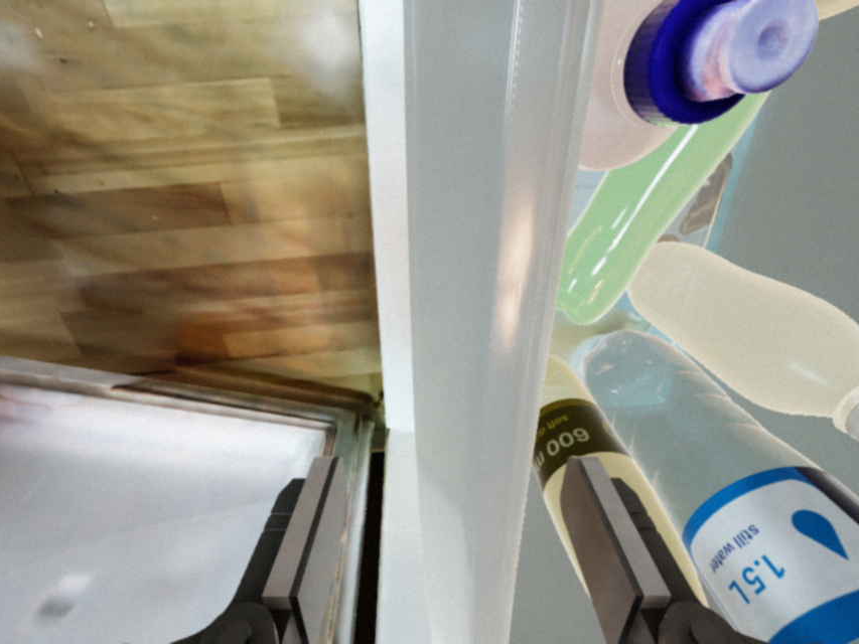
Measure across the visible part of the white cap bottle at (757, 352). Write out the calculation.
Real size ≈ 6.2 cm
Edges: (735, 391), (797, 287)
Apparent size = √((797 - 735)² + (391 - 287)²) = 121 px
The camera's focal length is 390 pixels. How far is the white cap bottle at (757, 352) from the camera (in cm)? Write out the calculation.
Distance = focal length × real size / apparent size = 390 × 6.2 / 121 = 20.0 cm
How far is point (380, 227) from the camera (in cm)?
31.5
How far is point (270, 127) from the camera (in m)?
0.349
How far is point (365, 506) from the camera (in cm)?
35.0
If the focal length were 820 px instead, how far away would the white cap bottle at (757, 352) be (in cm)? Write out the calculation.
Distance = focal length × real size / apparent size = 820 × 6.2 / 121 = 42.0 cm
